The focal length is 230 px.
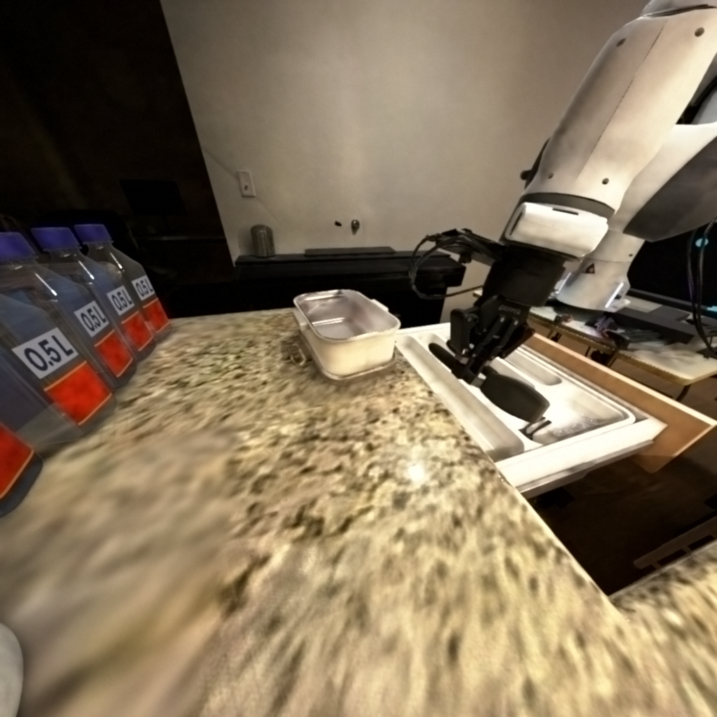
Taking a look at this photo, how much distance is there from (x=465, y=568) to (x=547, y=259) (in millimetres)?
294

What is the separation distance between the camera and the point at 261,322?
0.477m

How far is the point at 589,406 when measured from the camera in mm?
405

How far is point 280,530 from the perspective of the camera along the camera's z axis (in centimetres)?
17.0

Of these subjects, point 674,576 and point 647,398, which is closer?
point 674,576

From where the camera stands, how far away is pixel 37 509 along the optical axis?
180 mm

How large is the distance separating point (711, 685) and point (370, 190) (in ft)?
5.997

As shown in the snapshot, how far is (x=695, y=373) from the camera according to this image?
0.547 meters

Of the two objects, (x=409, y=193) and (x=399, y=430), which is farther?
(x=409, y=193)

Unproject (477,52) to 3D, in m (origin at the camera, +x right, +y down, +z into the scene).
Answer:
(0.654, -1.684, 1.254)

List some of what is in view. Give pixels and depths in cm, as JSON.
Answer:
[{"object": "black utensil", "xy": [531, 409], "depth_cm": 26.0}, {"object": "white container", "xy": [339, 330], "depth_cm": 41.4}]

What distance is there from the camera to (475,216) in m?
1.736

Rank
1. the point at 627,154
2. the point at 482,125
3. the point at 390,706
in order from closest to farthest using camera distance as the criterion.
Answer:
the point at 390,706
the point at 627,154
the point at 482,125

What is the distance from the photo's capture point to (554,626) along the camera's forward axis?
132 millimetres

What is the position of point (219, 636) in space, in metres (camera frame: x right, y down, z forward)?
(-0.078, 0.156, 0.128)

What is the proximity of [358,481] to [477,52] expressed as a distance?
218.2cm

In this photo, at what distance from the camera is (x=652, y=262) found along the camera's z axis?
3.130 ft

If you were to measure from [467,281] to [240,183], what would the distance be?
181.9cm
